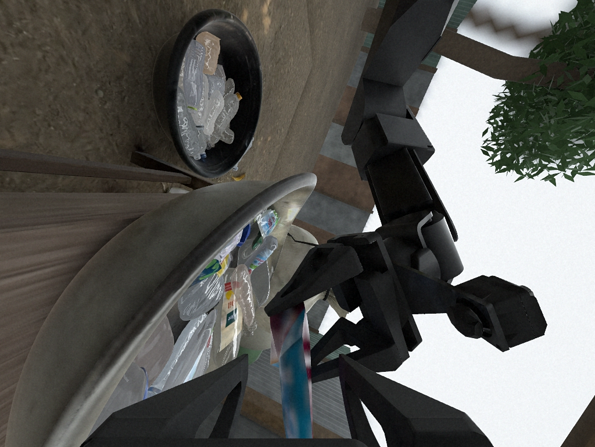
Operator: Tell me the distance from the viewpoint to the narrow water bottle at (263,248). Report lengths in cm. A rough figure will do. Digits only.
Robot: 50
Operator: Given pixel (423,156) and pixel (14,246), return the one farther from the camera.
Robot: pixel (423,156)
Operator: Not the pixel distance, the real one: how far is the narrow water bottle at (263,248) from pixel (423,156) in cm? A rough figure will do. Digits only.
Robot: 38
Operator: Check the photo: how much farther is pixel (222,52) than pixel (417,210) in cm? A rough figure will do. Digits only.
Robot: 54
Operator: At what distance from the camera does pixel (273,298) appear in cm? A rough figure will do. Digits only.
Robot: 16
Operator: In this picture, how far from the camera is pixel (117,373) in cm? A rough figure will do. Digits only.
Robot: 10
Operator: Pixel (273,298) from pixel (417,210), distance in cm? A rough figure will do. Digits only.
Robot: 23
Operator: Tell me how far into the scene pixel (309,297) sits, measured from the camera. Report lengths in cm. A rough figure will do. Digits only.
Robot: 14
